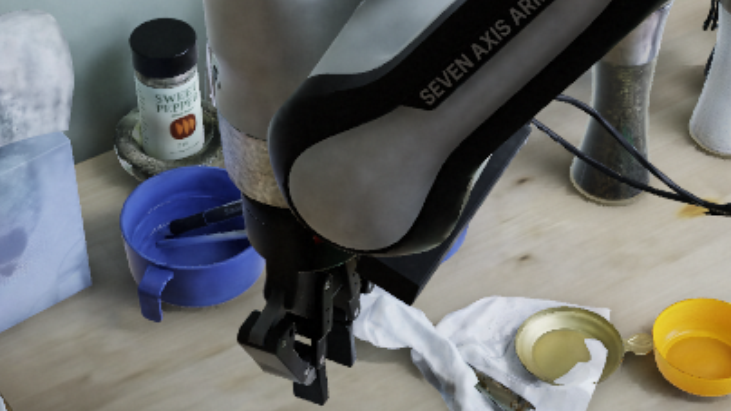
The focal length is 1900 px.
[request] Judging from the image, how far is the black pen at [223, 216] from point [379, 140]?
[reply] Approx. 0.53 m
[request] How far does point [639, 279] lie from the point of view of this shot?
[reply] Approx. 1.38 m
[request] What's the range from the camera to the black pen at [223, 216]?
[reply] Approx. 1.37 m
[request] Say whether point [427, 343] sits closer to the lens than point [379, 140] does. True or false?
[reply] False
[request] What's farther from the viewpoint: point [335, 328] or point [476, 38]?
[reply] Point [335, 328]
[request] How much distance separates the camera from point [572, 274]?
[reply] Approx. 1.39 m
